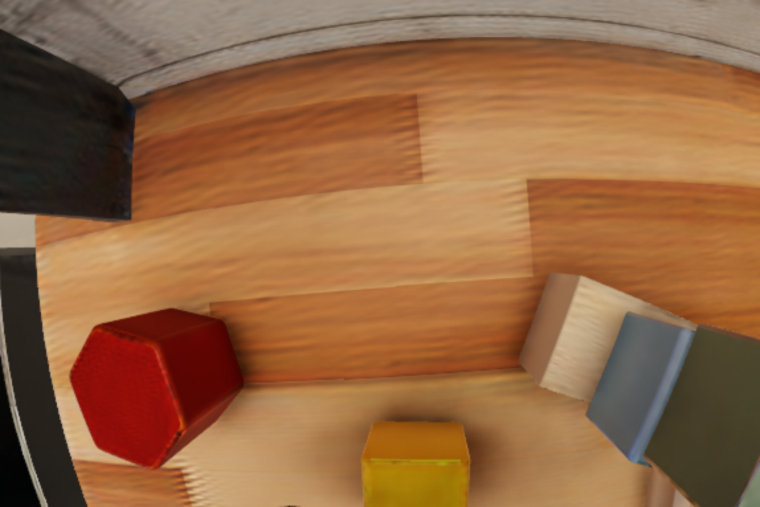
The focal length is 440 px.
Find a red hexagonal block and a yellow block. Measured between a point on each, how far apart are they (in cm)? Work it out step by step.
Red hexagonal block: at (167, 393), depth ≈ 9.4 cm
Yellow block: at (433, 475), depth ≈ 10.9 cm
Offset across the image ≈ 6.9 cm
Depth offset = 10.9 − 9.4 = 1.5 cm
Distance = √(offset across the image² + depth offset²) = √(6.9² + 1.5²) = 7.1 cm
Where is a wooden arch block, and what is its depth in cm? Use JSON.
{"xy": [560, 356], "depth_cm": 10.6}
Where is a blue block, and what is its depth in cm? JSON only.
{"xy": [642, 367], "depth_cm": 8.7}
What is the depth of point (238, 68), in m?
0.122
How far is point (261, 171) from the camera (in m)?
0.127
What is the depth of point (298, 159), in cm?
12.7
